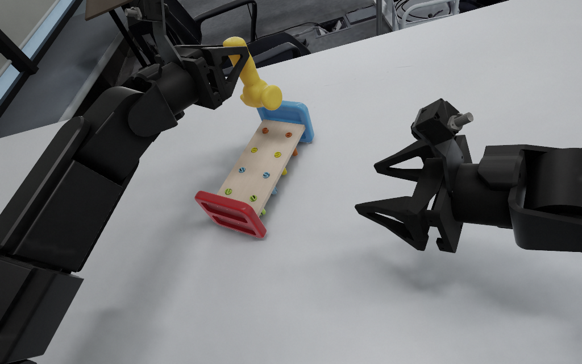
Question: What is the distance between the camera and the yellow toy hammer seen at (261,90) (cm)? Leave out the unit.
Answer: 49.1

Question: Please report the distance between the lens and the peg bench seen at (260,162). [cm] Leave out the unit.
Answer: 56.3

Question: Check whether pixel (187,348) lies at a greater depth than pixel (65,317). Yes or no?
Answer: No.

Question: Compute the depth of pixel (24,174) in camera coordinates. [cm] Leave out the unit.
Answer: 80.5

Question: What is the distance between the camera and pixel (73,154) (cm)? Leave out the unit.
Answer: 32.6

